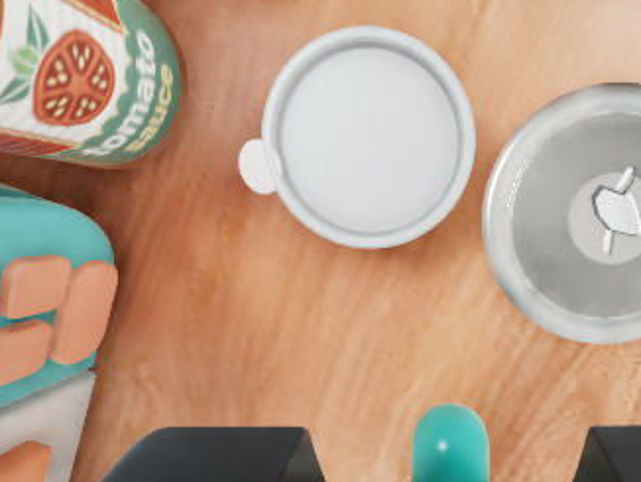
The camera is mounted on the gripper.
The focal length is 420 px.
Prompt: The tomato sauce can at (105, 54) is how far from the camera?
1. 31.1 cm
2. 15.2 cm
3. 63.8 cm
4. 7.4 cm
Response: 2

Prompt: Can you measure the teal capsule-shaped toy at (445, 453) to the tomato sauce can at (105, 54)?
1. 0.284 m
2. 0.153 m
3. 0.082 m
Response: 2

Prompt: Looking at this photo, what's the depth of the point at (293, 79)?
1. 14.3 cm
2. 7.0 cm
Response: 1

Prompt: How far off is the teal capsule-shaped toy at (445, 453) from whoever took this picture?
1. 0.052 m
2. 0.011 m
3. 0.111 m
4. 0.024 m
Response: 3

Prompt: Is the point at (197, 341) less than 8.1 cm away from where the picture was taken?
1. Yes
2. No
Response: 2

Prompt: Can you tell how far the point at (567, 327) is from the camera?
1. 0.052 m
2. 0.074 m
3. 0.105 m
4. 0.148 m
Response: 4

